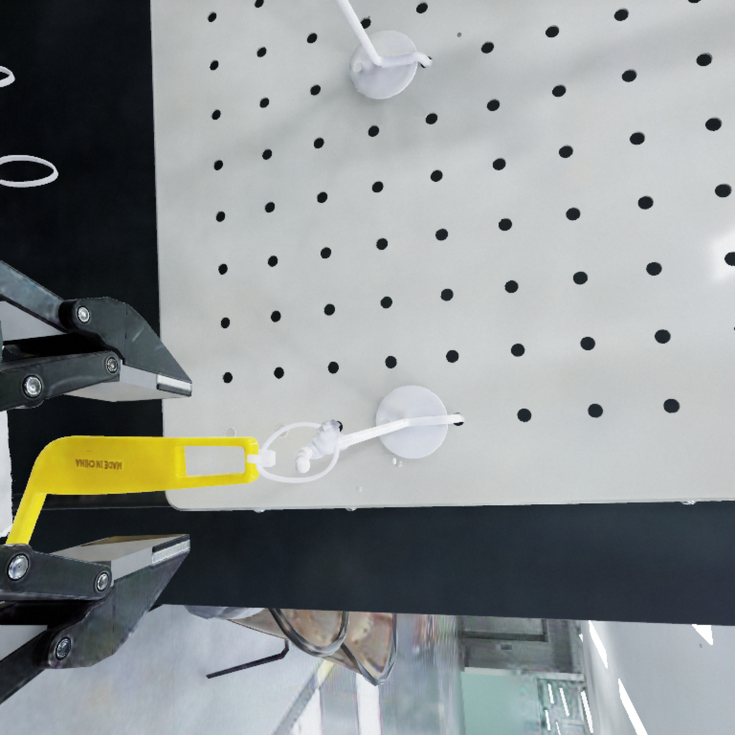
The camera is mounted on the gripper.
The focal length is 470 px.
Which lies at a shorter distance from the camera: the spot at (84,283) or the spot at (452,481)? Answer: the spot at (452,481)
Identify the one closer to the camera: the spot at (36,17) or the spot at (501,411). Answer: the spot at (501,411)
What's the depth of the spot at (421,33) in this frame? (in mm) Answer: 231 millimetres
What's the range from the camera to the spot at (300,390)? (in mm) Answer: 233 millimetres
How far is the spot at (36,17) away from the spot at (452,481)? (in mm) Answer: 486 millimetres
